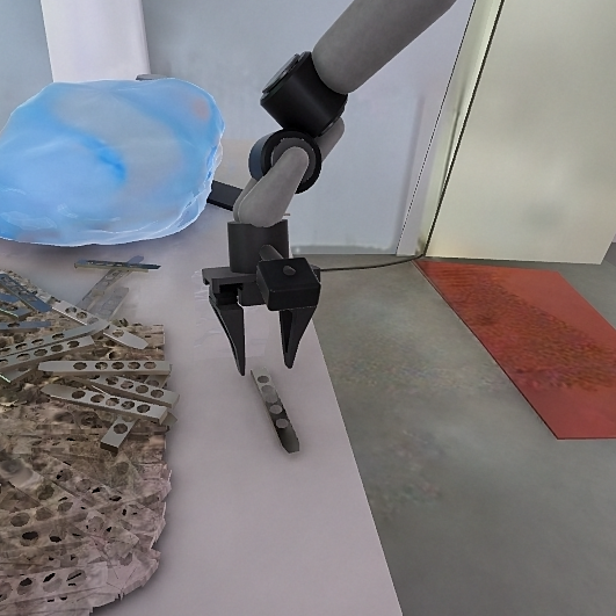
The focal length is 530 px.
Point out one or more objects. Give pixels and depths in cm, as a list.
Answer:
- blue plastic bag (125,135): 75.4 cm
- metal bracket (285,433): 48.7 cm

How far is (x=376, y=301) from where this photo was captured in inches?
88.41

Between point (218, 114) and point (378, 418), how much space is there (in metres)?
1.09

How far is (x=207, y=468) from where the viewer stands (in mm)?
456

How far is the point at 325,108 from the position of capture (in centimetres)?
46.2

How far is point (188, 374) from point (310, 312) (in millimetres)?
154

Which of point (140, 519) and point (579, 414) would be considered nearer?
point (140, 519)

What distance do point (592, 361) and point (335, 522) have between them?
186.6 centimetres

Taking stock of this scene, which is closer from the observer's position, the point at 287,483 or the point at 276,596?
the point at 276,596

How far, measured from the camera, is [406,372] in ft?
6.08

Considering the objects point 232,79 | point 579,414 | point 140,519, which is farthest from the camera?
point 232,79

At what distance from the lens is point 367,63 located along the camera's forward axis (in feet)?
1.45

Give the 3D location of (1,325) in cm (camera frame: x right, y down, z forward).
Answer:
(-32.2, 1.8, 55.1)

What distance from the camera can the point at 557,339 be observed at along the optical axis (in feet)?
6.88

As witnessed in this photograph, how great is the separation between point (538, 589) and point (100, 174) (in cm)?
125.1

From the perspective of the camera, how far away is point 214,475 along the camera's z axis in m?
0.45

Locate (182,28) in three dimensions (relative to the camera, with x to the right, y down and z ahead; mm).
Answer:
(-473, -1053, 1957)

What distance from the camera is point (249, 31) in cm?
200.2
